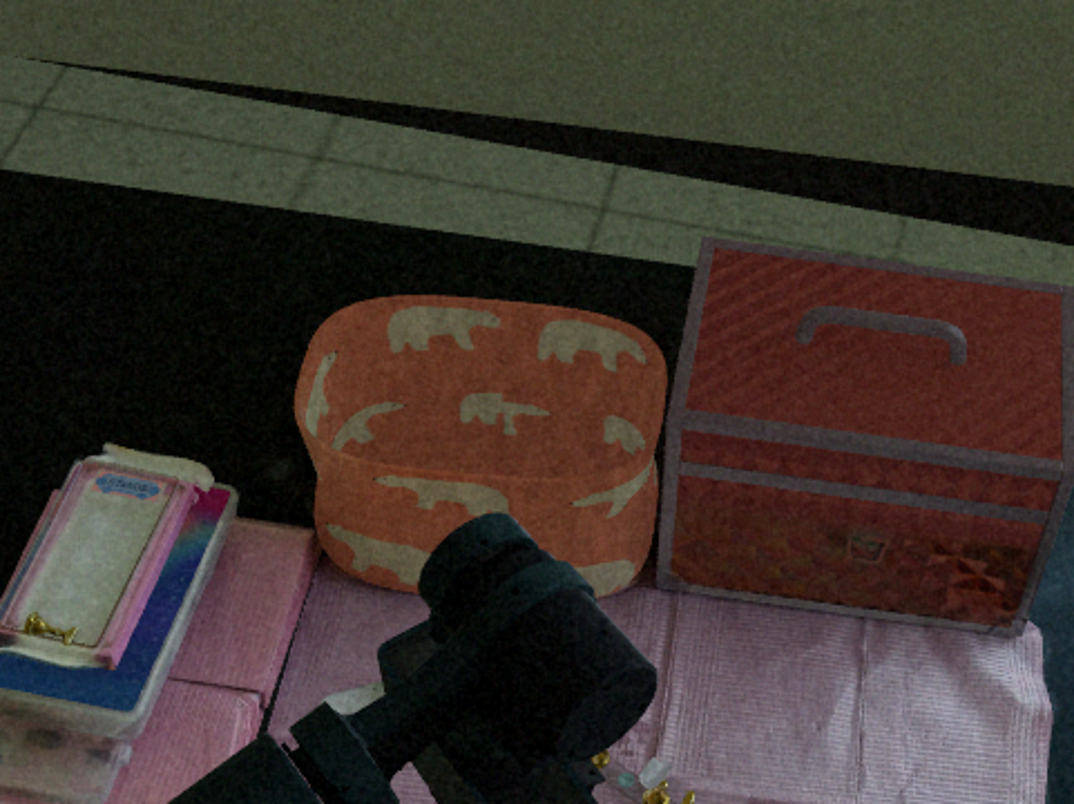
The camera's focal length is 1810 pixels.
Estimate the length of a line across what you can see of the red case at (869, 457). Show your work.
Actual span ~ 21.7 cm
Opposite edges: (848, 613), (897, 261)
Apparent span = sqrt((897 - 848)**2 + (613 - 261)**2) = 355 px
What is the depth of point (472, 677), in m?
0.723
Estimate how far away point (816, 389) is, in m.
1.024
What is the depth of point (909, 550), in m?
1.064
